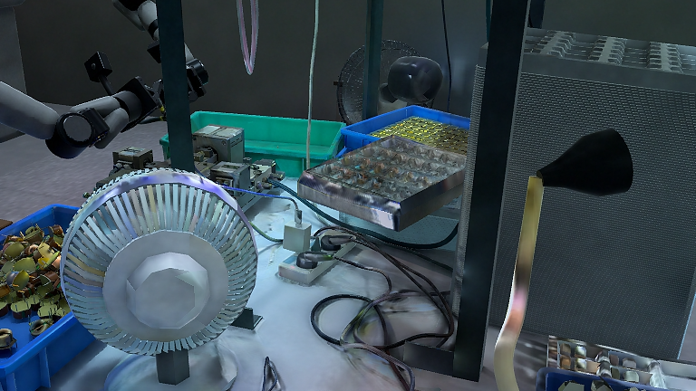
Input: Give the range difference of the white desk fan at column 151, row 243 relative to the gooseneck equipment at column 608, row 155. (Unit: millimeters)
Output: About 174 millimeters
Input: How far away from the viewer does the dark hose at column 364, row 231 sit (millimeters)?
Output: About 1306 millimeters
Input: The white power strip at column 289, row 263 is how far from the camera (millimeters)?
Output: About 1161 millimeters
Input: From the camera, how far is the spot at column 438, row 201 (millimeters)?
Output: About 1246 millimeters
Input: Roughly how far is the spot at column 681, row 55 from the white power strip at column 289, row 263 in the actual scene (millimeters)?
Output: About 710 millimeters
